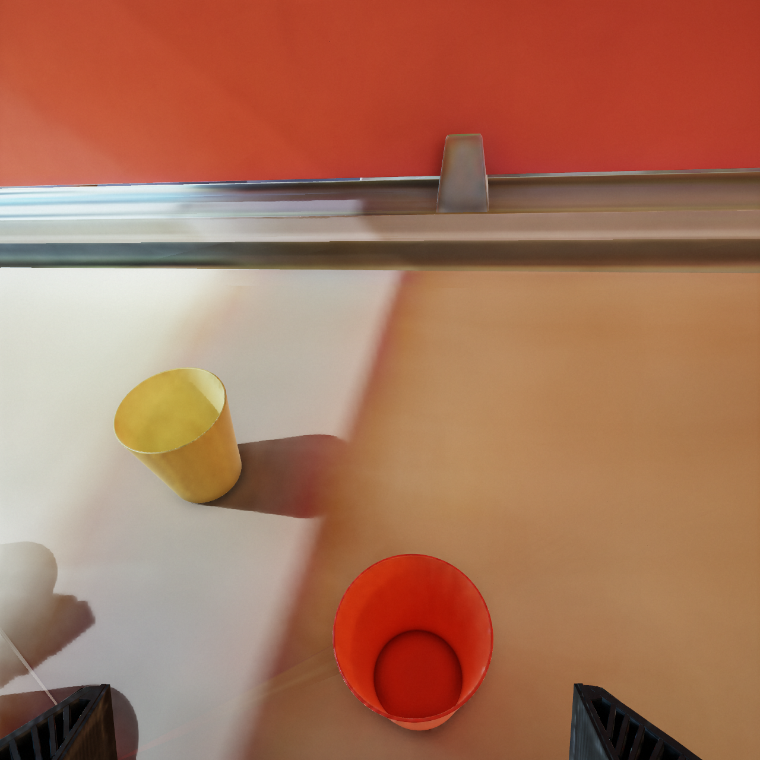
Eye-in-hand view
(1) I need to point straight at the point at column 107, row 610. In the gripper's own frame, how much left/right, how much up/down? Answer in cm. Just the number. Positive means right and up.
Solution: -17.7, -13.1
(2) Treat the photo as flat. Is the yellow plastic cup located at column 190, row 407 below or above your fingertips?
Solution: above
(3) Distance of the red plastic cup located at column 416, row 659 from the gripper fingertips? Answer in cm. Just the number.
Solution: 21.3
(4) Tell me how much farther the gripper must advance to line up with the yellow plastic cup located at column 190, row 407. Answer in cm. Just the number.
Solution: 28.7
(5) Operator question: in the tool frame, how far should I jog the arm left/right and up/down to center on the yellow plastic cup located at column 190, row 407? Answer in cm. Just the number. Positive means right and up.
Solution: -14.1, -1.5
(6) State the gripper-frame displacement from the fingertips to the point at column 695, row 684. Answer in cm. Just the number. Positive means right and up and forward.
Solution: 17.7, -13.5, 14.5
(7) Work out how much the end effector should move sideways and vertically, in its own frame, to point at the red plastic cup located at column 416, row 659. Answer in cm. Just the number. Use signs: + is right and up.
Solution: 2.3, -13.4
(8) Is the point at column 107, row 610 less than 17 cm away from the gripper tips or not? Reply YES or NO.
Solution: NO
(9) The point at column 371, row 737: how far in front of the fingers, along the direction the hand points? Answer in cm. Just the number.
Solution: 13.5
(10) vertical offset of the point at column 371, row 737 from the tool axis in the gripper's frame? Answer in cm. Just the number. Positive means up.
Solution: -16.0
